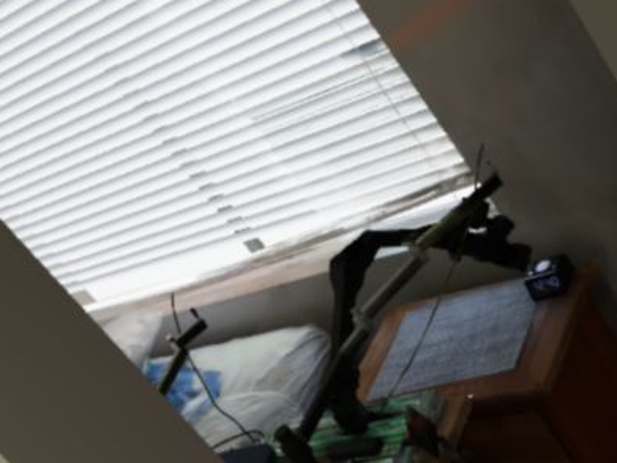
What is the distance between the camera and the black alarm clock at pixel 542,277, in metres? ~2.81 metres
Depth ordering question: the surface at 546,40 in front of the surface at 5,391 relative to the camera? No
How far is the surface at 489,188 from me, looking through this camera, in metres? ~2.44 metres
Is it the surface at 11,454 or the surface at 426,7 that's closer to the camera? The surface at 11,454
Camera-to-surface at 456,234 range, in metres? ~2.67 metres
